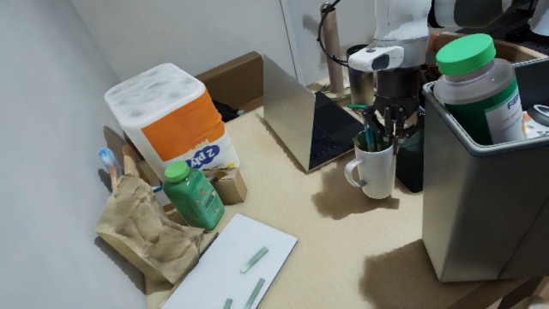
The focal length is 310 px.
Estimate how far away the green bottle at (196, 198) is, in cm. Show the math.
Real span ~ 10.9 cm
Opposite edges: (178, 212), (213, 187)
Span in pixels = sqrt((213 - 178)**2 + (212 - 187)**2) = 43 px
Distance from the camera = focal length * real span / span in pixels = 310 * 10.9 / 43 = 78.6 cm
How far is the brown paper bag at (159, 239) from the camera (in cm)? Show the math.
Real span ~ 24.5 cm
Opposite edges: (108, 198), (194, 268)
Span in pixels = sqrt((194 - 108)**2 + (268 - 198)**2) = 111 px
Distance from the camera = focal length * real span / span in pixels = 310 * 24.5 / 111 = 68.4 cm
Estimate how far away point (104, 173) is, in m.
0.80
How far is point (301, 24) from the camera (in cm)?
198.6
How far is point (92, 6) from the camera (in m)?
1.43
